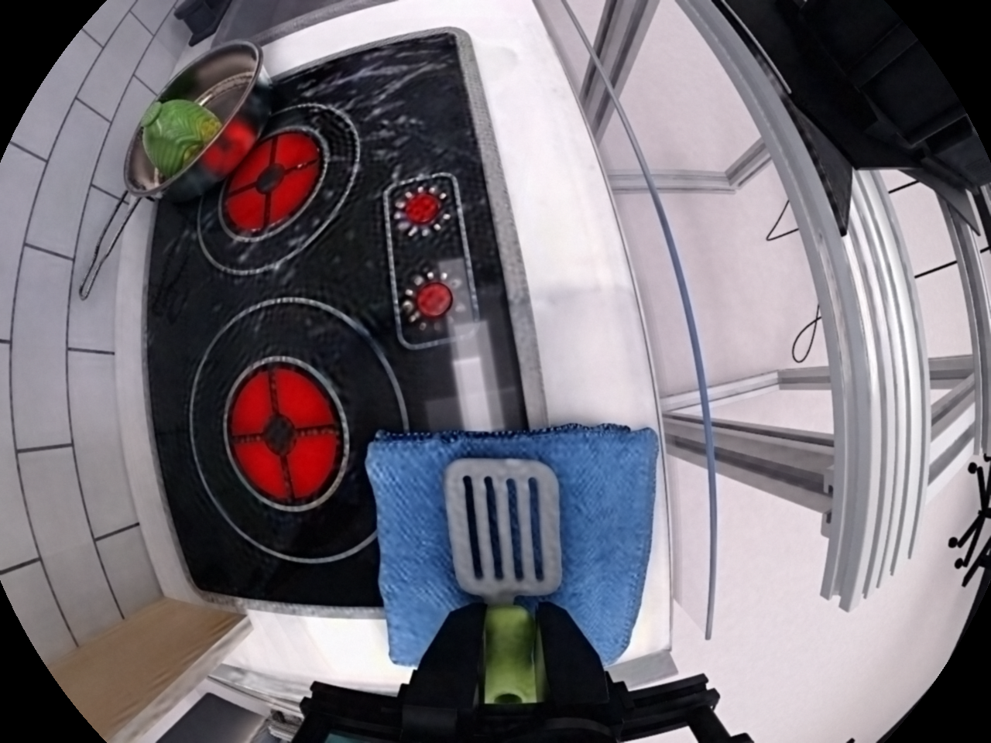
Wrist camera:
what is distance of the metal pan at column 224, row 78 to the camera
about 5.0 inches

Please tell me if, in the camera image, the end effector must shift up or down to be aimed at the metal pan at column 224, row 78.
up

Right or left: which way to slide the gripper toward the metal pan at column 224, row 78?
left

